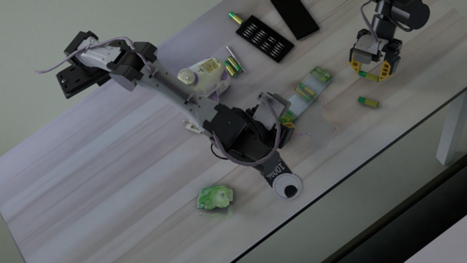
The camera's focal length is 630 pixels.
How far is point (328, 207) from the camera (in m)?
2.168
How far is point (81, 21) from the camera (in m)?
2.685
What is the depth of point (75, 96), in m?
2.547
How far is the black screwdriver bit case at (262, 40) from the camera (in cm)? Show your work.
Actual size ≈ 6.7 cm
Endpoints: (257, 49), (272, 28)
Size in pixels = sqrt((272 - 257)^2 + (49 - 28)^2) = 26 px
Distance = focal length * actual size / size in pixels = 630 * 6.7 / 26 = 162.3 cm
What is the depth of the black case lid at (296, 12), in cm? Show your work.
Actual size ≈ 6.4 cm
Endpoints: (284, 21), (305, 7)
Size in pixels = sqrt((305 - 284)^2 + (21 - 7)^2) = 25 px
Distance = focal length * actual size / size in pixels = 630 * 6.4 / 25 = 161.3 cm
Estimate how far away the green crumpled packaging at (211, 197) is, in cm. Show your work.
Actual size ≈ 8.2 cm
Endpoints: (198, 197), (233, 197)
Size in pixels = 233 - 198 = 35 px
Distance = focal length * actual size / size in pixels = 630 * 8.2 / 35 = 147.6 cm
